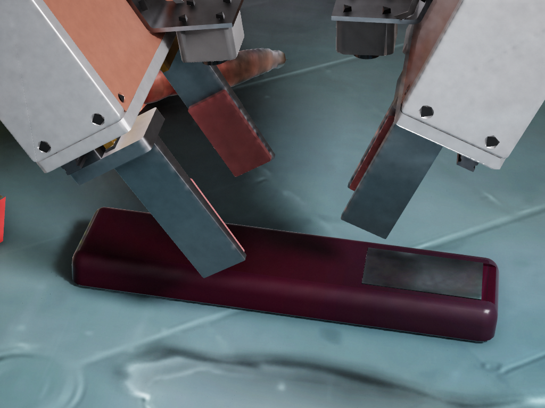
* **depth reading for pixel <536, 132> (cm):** 76.0
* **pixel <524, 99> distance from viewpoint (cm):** 46.8
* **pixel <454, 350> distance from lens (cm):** 59.2
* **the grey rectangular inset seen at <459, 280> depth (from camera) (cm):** 60.5
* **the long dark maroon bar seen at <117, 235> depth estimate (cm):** 62.3
